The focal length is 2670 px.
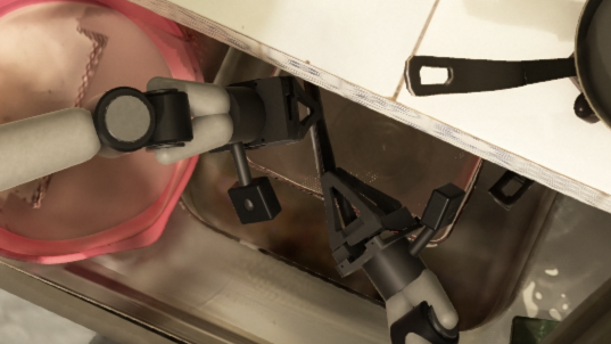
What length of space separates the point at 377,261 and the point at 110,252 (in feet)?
0.910

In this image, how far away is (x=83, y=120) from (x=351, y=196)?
355 millimetres

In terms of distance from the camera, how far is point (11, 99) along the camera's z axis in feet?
9.450

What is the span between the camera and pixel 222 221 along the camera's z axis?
3059mm

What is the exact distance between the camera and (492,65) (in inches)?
96.43

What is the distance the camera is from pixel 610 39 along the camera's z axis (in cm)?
250.6

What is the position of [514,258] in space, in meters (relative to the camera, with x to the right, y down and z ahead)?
(0.238, 0.098, 3.038)

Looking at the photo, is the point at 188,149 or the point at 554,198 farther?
the point at 554,198

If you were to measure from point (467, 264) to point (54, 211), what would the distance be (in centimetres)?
49.9

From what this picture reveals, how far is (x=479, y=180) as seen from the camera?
3074 millimetres

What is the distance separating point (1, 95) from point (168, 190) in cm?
21.3

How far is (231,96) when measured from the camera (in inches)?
104.52

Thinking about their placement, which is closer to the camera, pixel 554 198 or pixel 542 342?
pixel 542 342

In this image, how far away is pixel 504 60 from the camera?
2453 mm

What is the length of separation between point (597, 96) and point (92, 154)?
48.6 cm

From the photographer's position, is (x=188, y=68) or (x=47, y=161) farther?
(x=188, y=68)

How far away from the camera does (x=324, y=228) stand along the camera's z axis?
3066 mm

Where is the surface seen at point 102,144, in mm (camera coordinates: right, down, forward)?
(-195, -27, 2567)

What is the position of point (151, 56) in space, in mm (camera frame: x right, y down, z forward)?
(-166, -125, 2887)

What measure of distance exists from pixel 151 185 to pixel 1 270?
1.115 ft

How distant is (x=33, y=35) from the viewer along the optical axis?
2.890 meters
